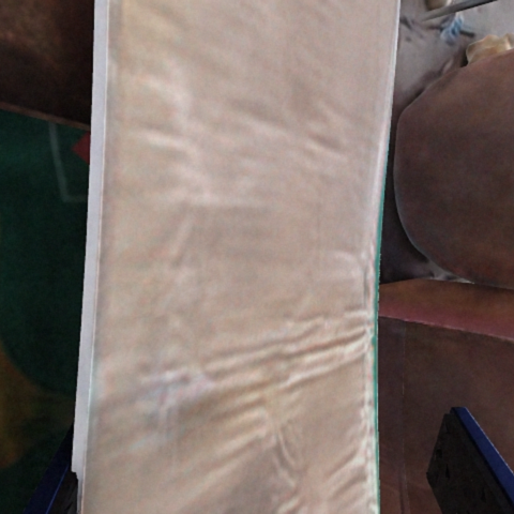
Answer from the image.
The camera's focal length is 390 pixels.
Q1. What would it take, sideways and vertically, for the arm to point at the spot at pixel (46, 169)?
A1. Left by 138 mm, then up by 34 mm.

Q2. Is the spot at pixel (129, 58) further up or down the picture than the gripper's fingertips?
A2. Up.

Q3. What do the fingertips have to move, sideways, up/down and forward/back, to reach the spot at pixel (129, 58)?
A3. Left by 33 mm, then up by 95 mm, then forward by 21 mm.

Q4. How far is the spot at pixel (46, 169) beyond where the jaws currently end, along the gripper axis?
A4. 183 mm.

